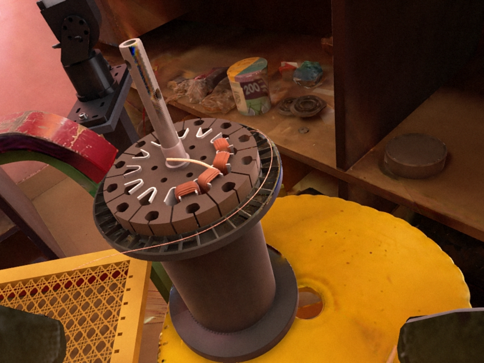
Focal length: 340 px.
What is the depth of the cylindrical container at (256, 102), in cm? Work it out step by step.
True size ≈ 7.6 cm
Edge pixels: (234, 100), (269, 91)
Size in pixels = √((269 − 234)² + (100 − 91)²) = 36 px
Distance = focal length × true size / size in pixels = 340 × 7.6 / 36 = 71.8 cm
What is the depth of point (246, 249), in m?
0.291
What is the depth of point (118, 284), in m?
0.423
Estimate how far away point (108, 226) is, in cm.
26.6
